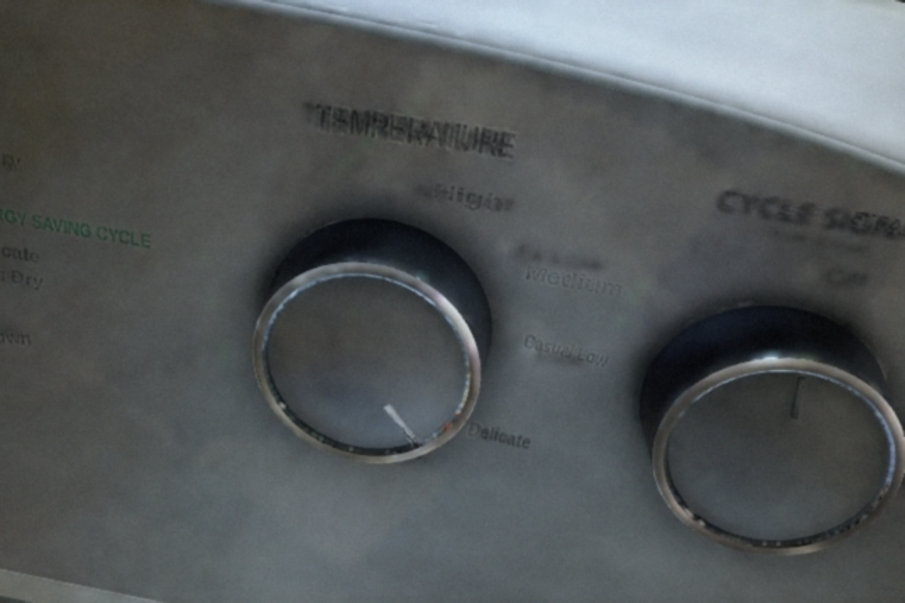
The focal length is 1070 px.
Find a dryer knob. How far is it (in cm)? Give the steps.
Pixel: (347, 356)
Edge pixels: (335, 456), (411, 226)
Size in the image = √((411 − 335)² + (456 − 226)²) = 242 px
True size ≈ 5.3 cm
Depth = focal length × true size ÷ size in the image = 1070 × 5.3 ÷ 242 = 23.4 cm
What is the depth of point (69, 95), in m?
0.228
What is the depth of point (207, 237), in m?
0.239
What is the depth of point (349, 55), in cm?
21.5
